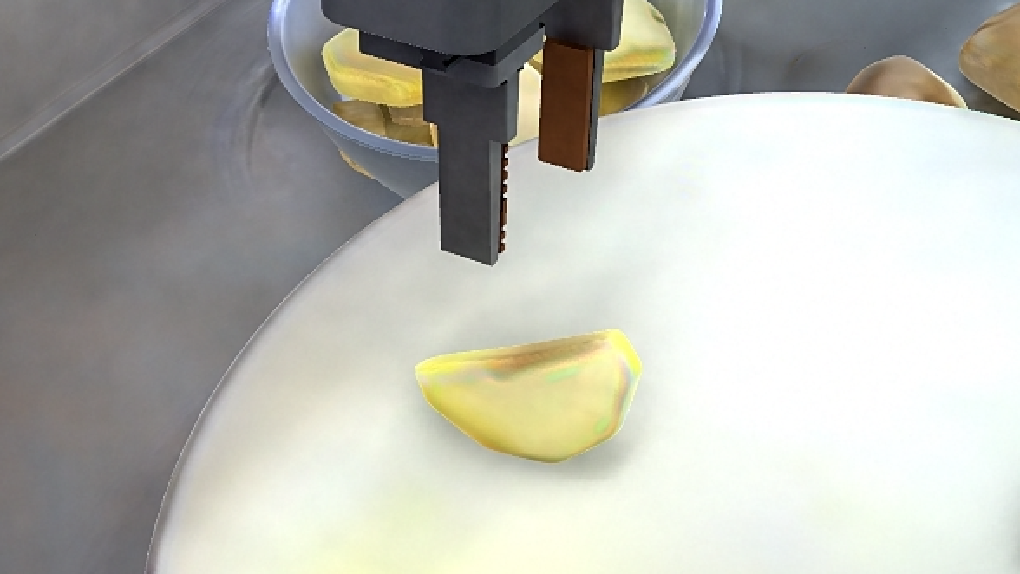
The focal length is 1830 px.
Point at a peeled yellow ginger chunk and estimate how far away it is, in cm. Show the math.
Location: (561, 399)
Opposite edges: (524, 345), (542, 462)
Apparent size = √((542 - 524)² + (462 - 345)²) = 118 px
True size ≈ 3.6 cm
Distance = focal length · true size / apparent size = 1830 · 3.6 / 118 = 55.8 cm
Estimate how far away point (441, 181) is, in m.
0.472
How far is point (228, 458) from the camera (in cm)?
55.6
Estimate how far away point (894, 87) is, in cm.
68.5
